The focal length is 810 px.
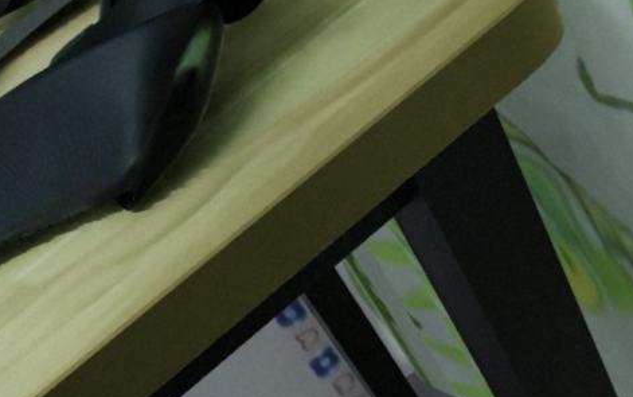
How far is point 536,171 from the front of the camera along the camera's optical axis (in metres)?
0.376

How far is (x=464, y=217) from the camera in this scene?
1.012 feet

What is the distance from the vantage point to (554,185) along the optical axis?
37.2cm

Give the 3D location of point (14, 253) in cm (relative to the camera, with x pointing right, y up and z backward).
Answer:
(-10.7, -2.0, -27.9)

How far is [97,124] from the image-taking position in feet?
0.891

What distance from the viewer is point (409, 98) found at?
23.9 centimetres

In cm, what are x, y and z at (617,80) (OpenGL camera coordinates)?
(10.1, 4.0, -28.1)

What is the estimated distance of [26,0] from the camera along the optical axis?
1.701 ft

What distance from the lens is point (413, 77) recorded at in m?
0.243

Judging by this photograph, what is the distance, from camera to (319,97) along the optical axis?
0.854 feet

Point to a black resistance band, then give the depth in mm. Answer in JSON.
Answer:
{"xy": [31, 133], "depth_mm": 278}

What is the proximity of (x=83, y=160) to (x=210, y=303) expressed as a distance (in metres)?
0.077

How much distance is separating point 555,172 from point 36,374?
0.240 meters

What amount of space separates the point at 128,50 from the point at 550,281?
19.6 centimetres
